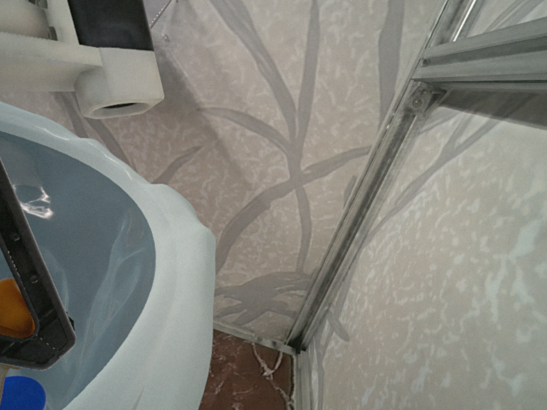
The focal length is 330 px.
depth at the spot at pixel [285, 374]: 41.6 centimetres
deeper of the spot at pixel [239, 338] and the spot at pixel [26, 47]: The spot at pixel [239, 338]
Distance (the spot at pixel [239, 338], the spot at pixel [107, 50]): 40.5 centimetres
the spot at pixel [266, 366] or the spot at pixel [32, 245] farther away: The spot at pixel [266, 366]
dist the spot at pixel [9, 394] to the spot at pixel [26, 47]: 14.6 centimetres
dist the spot at pixel [285, 374] to the spot at pixel [32, 245]: 38.8 centimetres
